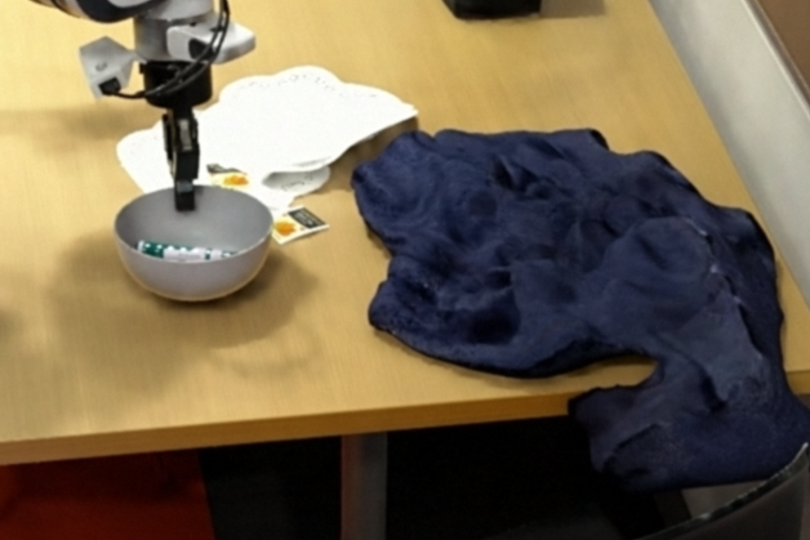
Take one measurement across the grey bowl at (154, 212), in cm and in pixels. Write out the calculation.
Real size ≈ 16.3 cm
Opposite edges: (116, 242), (270, 242)
Apparent size = 270 − 116 = 154 px
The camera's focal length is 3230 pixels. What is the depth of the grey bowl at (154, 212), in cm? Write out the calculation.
Distance from the camera = focal length × real size / apparent size = 3230 × 16.3 / 154 = 341.9 cm
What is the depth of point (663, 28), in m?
4.18
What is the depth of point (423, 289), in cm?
342.3
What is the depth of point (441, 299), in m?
3.44
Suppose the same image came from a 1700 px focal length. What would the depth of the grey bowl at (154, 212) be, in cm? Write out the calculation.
Distance from the camera = focal length × real size / apparent size = 1700 × 16.3 / 154 = 179.9 cm
